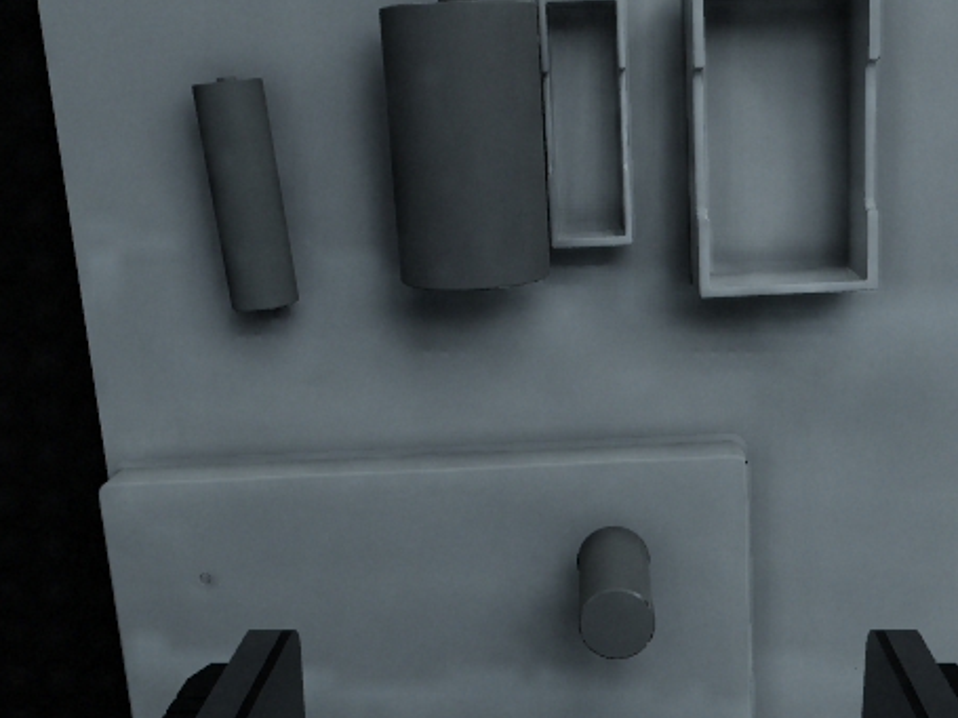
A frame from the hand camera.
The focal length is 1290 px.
Teleop check — nudging the hand 4 in forward, would it still be short of the gray cylinder peg located at column 617, row 567?
Answer: No
What's the forward offset of the thick gray cylinder located at column 457, row 205 from the fingertips along the tool axis? A rough figure will do.
Answer: Looks like 3 in.
Are my fingertips within 8.4 in of the thin gray rod?
Answer: Yes
